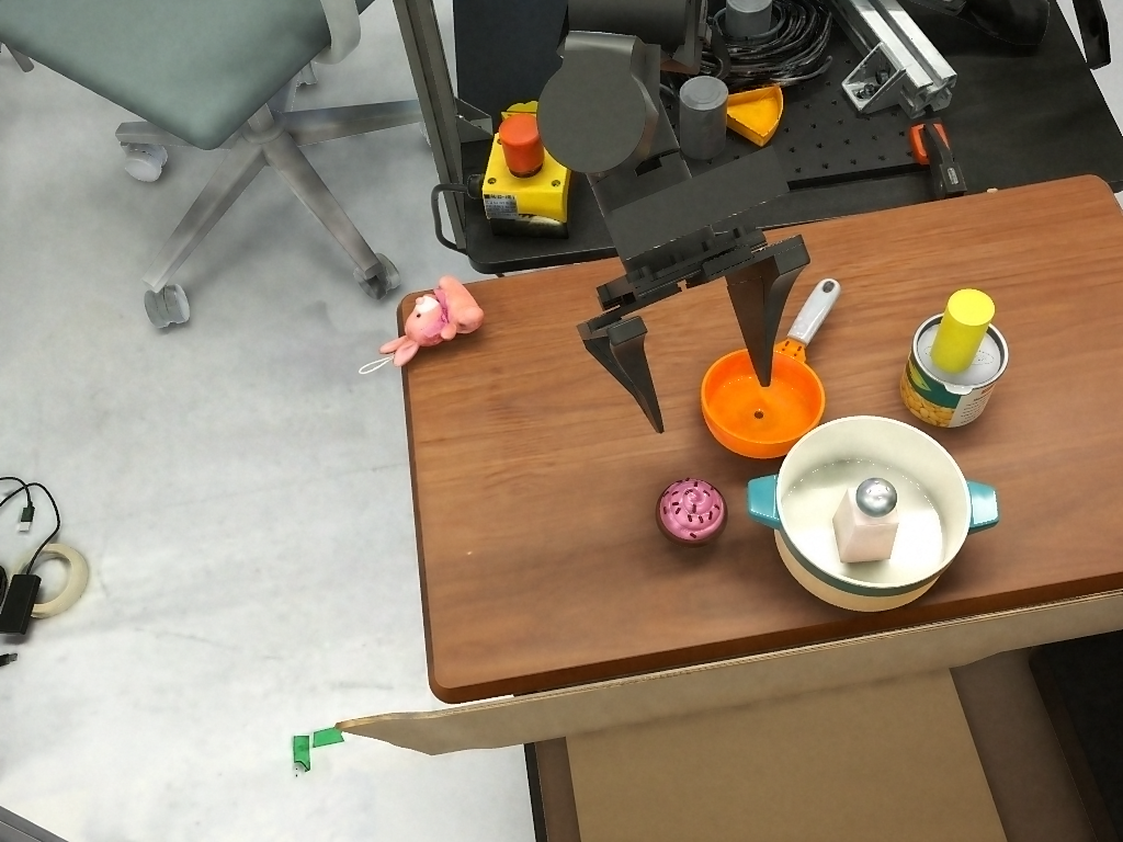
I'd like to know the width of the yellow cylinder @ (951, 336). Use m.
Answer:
0.029 m
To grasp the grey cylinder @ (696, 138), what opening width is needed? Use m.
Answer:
0.042 m
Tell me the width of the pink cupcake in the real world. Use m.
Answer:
0.050 m
